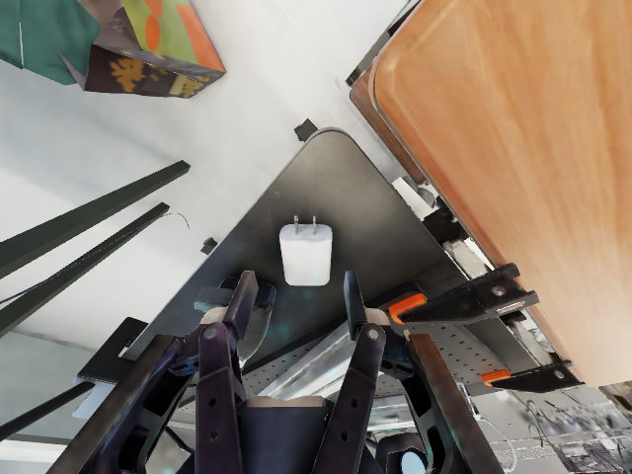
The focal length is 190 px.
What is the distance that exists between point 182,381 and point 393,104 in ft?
0.561

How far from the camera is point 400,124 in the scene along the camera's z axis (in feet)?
0.319

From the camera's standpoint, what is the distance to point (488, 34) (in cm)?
7.7

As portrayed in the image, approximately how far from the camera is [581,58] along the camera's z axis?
81mm

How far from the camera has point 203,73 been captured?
0.590 meters

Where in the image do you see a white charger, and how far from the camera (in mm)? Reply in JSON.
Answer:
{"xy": [299, 260], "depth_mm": 143}

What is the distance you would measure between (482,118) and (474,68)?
0.023 meters

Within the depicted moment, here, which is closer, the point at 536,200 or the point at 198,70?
the point at 536,200

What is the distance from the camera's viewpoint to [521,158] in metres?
0.104

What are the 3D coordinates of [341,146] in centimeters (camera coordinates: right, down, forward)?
(1.6, -5.6, 11.8)

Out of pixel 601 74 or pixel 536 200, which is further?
pixel 536 200

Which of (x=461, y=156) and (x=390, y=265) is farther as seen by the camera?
(x=390, y=265)

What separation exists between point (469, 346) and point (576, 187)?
22.2cm

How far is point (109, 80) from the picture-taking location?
15.02 inches

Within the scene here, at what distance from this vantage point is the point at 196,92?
703 millimetres

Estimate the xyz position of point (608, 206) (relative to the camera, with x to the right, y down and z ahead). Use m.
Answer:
(0.187, -0.019, 0.122)

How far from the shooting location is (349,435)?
6.1 cm

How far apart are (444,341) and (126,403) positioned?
0.971 feet
